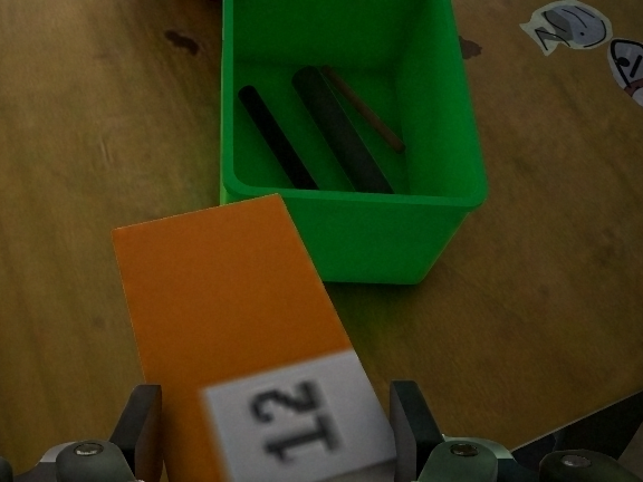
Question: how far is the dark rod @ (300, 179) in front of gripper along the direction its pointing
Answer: 198 millimetres or so.

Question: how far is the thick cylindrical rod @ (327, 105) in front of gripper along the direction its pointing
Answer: 222 millimetres or so.

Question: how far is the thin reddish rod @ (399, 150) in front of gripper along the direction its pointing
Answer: 224 millimetres or so.

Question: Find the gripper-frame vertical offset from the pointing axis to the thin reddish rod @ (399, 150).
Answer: It's 48 millimetres up in the gripper's frame.

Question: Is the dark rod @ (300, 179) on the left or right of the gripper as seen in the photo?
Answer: Right, that's it.

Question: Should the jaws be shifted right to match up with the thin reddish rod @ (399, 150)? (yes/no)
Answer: Yes

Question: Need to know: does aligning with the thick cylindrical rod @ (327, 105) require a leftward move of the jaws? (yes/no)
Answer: No

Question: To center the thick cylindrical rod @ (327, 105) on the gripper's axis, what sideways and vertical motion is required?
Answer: Shift 26 millimetres right and 71 millimetres up.

